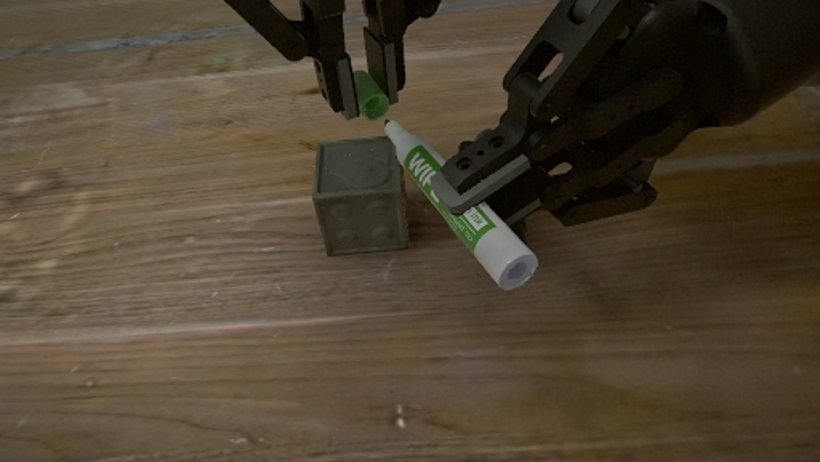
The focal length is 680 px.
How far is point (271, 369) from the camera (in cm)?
38.4
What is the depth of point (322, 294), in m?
0.42
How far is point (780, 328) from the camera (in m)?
0.38
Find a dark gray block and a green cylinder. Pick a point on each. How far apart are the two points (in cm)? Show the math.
Dark gray block: at (346, 194), depth ≈ 40.3 cm
Green cylinder: at (369, 108), depth ≈ 35.5 cm
Gap in the image plane ≈ 4.6 cm
Depth gap = 40.3 - 35.5 = 4.8 cm
Total distance = √(gap in the image plane² + depth gap²) = √(4.6² + 4.8²) = 6.6 cm
